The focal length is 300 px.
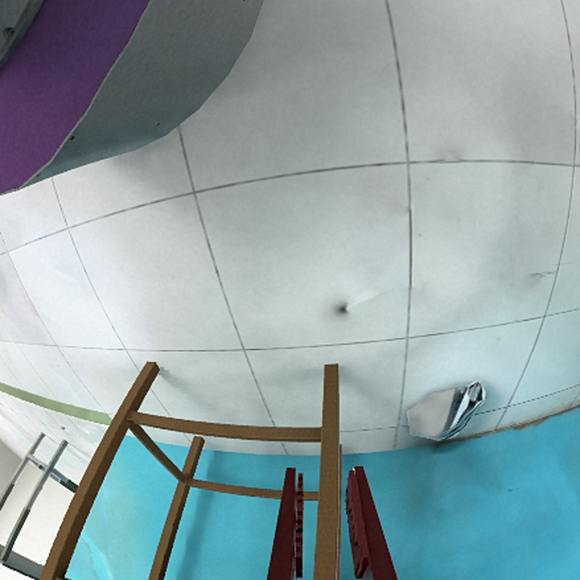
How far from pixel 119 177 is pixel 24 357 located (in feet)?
3.915

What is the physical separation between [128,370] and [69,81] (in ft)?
2.974

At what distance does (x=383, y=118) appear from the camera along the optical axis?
1.403ft

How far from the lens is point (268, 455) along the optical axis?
41.07 inches

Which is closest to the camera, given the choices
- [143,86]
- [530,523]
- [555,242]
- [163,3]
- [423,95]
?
[163,3]

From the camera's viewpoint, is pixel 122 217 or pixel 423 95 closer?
pixel 423 95

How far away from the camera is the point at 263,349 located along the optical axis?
733 mm

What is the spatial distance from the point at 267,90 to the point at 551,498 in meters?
1.413

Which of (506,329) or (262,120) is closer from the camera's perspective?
(262,120)

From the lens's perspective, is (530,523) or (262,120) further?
(530,523)

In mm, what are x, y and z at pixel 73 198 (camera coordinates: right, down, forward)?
(-532, -213, 572)

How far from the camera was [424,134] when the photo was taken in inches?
16.92

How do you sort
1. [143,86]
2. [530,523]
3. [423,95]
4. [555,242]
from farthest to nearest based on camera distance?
[530,523], [555,242], [423,95], [143,86]

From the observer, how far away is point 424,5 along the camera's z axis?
0.986 ft

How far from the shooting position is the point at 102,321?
77.2 cm

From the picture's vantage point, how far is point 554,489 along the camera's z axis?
57.4cm

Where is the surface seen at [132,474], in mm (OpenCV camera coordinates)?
(-685, 797, 995)

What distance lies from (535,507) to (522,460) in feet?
0.669

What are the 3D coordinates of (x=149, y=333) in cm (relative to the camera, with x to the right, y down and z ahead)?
(-38.9, 12.3, 76.2)

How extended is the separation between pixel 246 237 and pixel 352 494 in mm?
529

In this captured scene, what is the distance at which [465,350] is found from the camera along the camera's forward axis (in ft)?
2.195

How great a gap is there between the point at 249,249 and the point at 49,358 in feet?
3.549

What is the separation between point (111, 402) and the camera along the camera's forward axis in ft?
3.369
